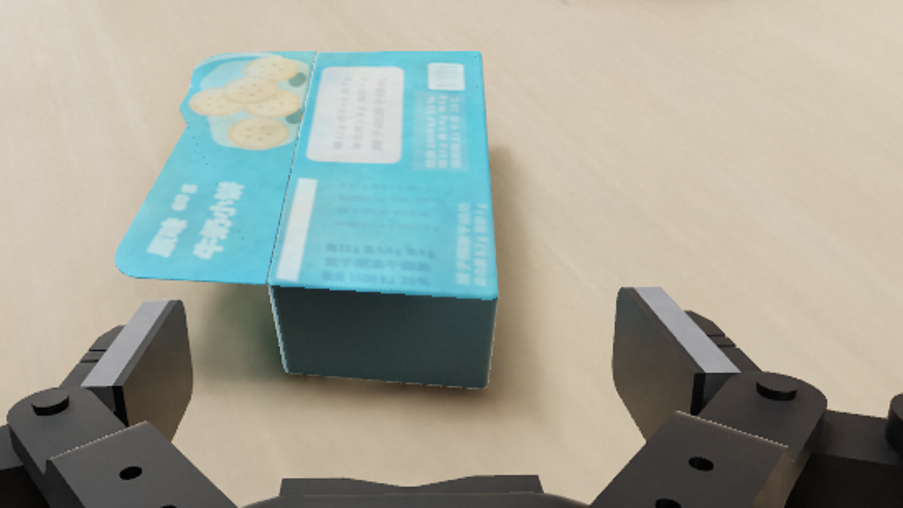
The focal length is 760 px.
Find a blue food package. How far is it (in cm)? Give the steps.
Position in the image: (396, 187)
Endpoints: (133, 220), (494, 220)
Size in pixels = 494 - 133 = 361 px
Actual size ≈ 10.1 cm
Distance from the camera = focal length · actual size / size in pixels = 760 · 10.1 / 361 = 21.3 cm
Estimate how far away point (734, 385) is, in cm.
10.5
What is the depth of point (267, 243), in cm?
20.4
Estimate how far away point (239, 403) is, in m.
0.214
